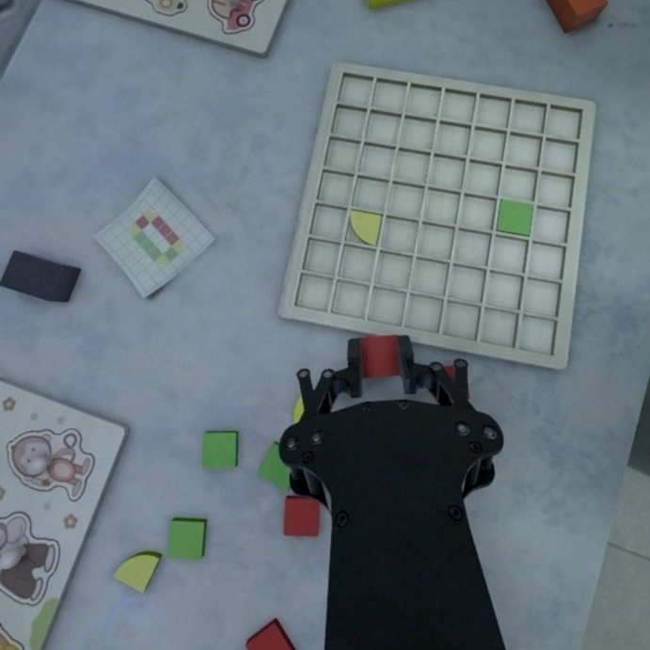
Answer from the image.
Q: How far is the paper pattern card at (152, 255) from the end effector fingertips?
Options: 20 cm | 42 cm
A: 20 cm
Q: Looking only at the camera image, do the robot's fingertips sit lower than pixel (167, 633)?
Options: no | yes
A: no
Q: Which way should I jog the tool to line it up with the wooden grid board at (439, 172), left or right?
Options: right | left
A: right
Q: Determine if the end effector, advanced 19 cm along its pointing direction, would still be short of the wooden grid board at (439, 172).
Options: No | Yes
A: No
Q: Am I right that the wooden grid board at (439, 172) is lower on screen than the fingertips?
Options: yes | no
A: no
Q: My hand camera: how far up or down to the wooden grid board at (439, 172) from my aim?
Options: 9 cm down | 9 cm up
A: 9 cm up
